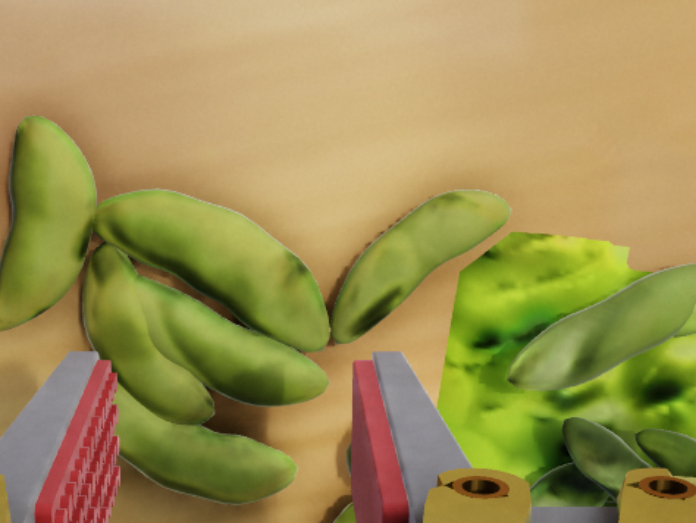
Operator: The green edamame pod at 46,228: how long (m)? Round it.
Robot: 0.04 meters
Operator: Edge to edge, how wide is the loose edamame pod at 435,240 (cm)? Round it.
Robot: 1 centimeter
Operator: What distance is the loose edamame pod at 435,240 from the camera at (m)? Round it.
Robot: 0.24 meters
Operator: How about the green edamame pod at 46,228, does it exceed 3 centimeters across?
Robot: no
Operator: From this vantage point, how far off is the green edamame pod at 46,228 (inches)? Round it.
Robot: 9 inches
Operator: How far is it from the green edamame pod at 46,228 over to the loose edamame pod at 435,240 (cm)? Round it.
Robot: 7 centimeters
